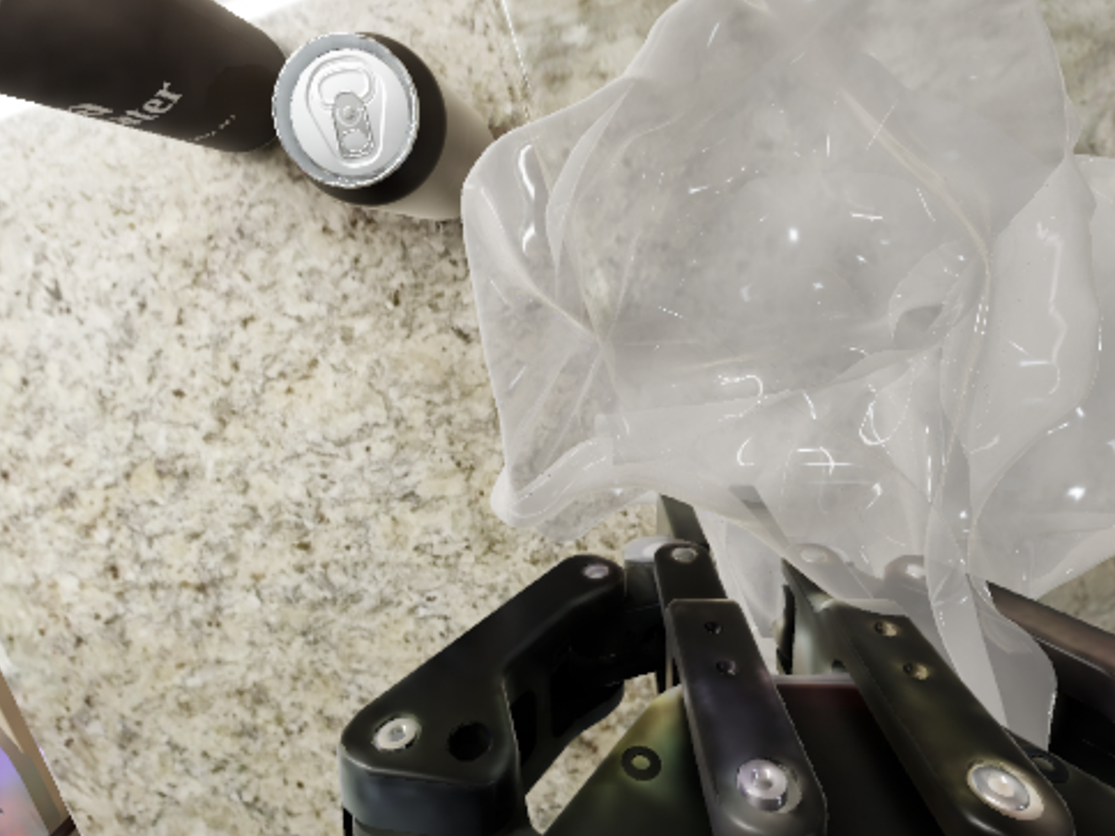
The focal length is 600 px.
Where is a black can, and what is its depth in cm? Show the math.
Position in the image: (346, 137)
Opposite edges: (342, 202), (413, 51)
Size in pixels = √((413 - 342)² + (202 - 51)²) = 167 px
Actual size ≈ 6.3 cm
Depth = focal length × actual size / size in pixels = 600 × 6.3 / 167 = 22.6 cm
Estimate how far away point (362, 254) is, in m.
0.352
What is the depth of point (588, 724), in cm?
11.1
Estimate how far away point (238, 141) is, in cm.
32.3
